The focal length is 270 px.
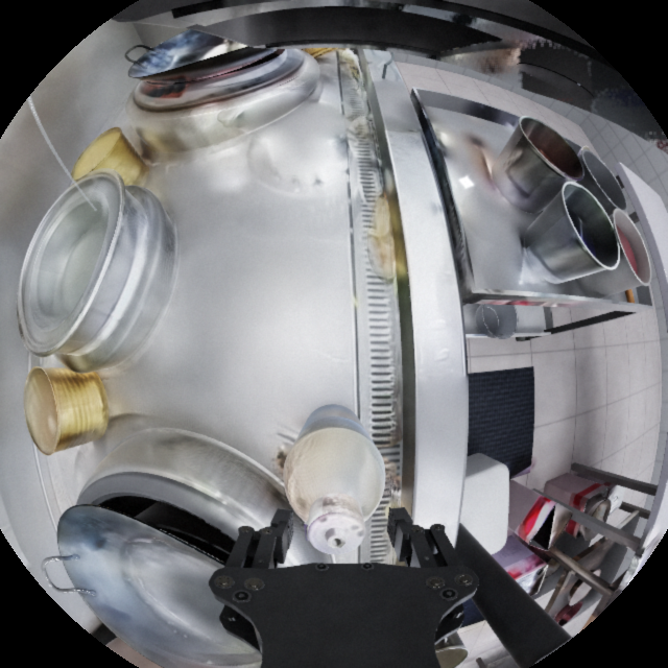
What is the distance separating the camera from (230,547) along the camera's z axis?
0.26m

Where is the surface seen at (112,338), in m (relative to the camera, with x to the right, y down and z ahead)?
(-0.363, 0.008, 0.330)

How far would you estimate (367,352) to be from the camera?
1.342ft

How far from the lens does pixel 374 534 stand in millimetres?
362

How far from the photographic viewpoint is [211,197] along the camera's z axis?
451 mm

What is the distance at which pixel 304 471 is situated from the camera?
0.537ft

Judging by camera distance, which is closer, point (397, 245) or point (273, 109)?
point (397, 245)

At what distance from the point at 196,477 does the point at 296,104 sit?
0.80 metres

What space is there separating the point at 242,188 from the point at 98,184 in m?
0.29

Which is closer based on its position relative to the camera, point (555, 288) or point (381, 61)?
point (555, 288)

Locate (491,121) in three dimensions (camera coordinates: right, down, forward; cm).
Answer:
(45.5, -61.5, 50.1)

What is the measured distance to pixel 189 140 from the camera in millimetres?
431

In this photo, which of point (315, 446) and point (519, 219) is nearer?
point (315, 446)

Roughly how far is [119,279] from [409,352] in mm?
441

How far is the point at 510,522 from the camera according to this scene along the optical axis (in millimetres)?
818

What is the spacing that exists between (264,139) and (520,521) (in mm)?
1644

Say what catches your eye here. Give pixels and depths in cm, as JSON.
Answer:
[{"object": "open rectangular tin", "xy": [532, 523], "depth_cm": 70.4}, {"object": "steel wok burner surround", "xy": [225, 468], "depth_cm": 33.8}, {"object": "plastic sauce bottle", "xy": [324, 446], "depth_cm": 18.1}, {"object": "gold tin can", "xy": [77, 419], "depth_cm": 29.3}, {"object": "steel water basin", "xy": [89, 294], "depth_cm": 26.0}]

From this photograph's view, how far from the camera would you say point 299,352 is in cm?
40.6
